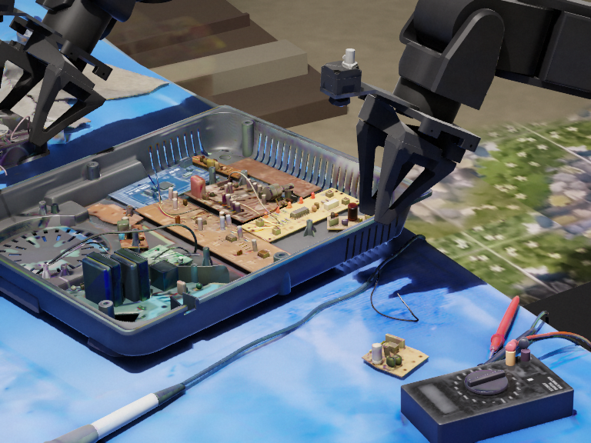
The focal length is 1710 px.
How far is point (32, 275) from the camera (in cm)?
147.2
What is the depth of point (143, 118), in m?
1.89
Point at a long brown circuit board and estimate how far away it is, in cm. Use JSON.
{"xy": [208, 231], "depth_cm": 160.4}
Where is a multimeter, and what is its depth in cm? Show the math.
Pixel: (516, 383)
Edge pixels: (404, 415), (556, 373)
Span in the image = √((556 - 404)² + (415 - 373)²) = 158 px
Physical span ≈ 12.4 cm
Distance from the camera = focal length · physical span / span in the image = 1710 · 12.4 / 158 = 134.2 cm
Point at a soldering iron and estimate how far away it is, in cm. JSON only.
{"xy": [80, 433], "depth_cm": 129.7}
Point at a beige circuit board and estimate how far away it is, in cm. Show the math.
Pixel: (388, 352)
Edge pixels: (374, 343), (413, 369)
Span in the image = √((413 - 374)² + (369 - 343)²) = 47 px
Physical span ≈ 3.8 cm
Distance from the camera = focal length · physical span / span in the image = 1710 · 3.8 / 47 = 138.3 cm
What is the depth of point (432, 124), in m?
1.39
